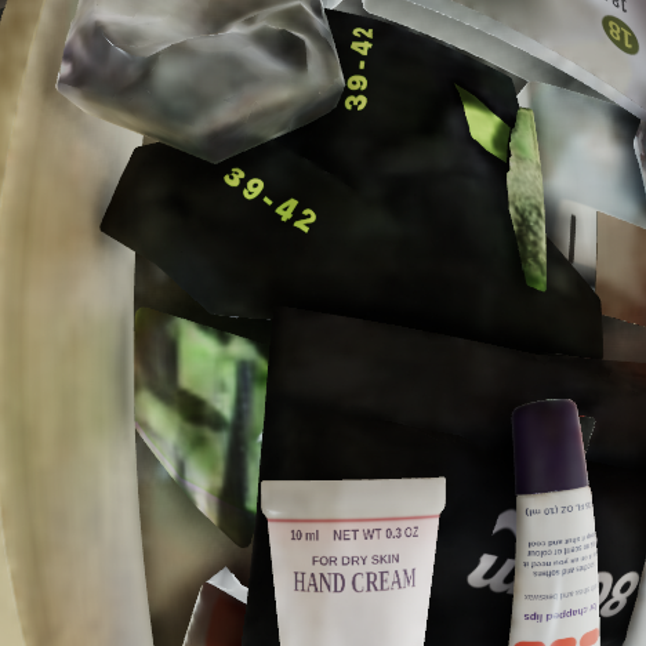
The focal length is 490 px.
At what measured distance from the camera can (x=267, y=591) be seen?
103 millimetres

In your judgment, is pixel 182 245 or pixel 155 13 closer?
pixel 155 13

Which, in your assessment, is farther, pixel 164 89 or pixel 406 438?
pixel 406 438

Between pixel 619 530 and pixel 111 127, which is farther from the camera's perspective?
pixel 111 127

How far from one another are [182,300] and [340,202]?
6.4 centimetres

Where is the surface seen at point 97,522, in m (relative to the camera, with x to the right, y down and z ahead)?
(-0.061, 0.052, 0.113)

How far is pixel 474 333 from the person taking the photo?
13.2 cm

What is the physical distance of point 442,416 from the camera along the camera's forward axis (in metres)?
0.114

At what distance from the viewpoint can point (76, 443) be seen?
10.6 centimetres

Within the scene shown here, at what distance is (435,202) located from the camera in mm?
127

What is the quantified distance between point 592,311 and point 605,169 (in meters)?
0.055

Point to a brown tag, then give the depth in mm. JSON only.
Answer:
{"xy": [630, 293], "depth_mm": 145}

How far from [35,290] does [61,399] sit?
2.7 centimetres

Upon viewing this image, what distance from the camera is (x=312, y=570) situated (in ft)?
0.223

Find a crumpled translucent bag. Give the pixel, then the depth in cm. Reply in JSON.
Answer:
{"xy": [152, 31], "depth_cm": 9.0}

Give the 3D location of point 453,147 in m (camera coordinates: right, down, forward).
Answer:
(0.037, -0.050, 0.130)

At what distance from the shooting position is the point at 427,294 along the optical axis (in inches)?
5.13

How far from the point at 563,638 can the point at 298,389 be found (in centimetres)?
8.5

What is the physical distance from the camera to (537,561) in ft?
0.293
